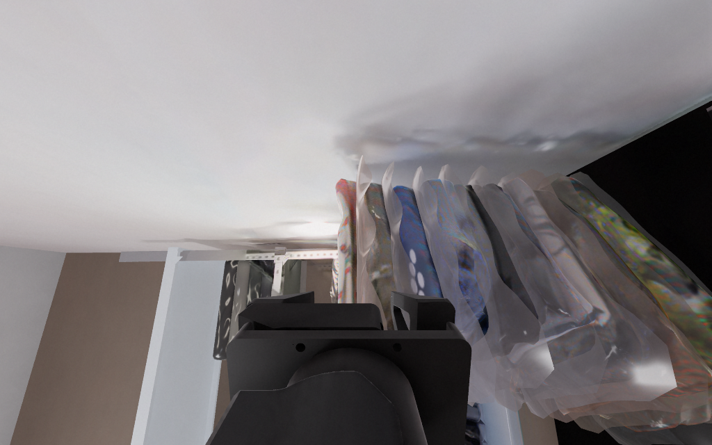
- What depth would a depth sensor at the camera report for the bagged patterned garment at pixel x=358, y=284? [metres] Just the number.
= 0.218
- Give me the depth of point x=355, y=359. [metres] Just the number.
= 0.092
- What is the Euclidean distance between point x=302, y=411 and the bagged patterned garment at pixel x=358, y=284? [metres] Just the number.
= 0.154
- Please report the distance between the lens and point x=464, y=279. [metres] Just the number.
= 0.248
- Looking at this photo, what's the depth of point x=610, y=217? [metres] Just the number.
= 0.277
